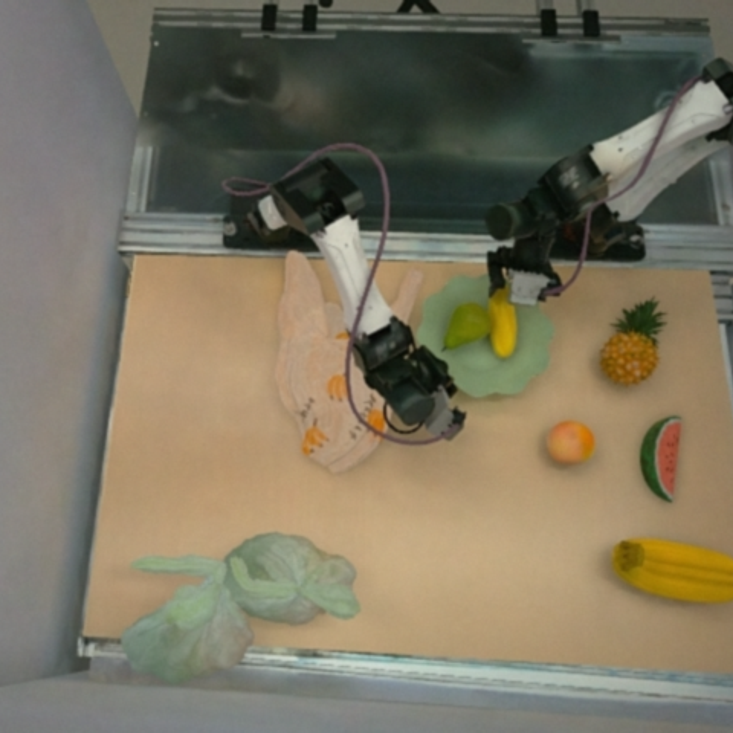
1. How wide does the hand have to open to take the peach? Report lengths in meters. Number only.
0.076
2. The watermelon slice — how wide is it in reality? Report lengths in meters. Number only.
0.061
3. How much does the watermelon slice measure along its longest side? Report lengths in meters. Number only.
0.131
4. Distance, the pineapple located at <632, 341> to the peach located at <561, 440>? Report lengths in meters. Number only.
0.219
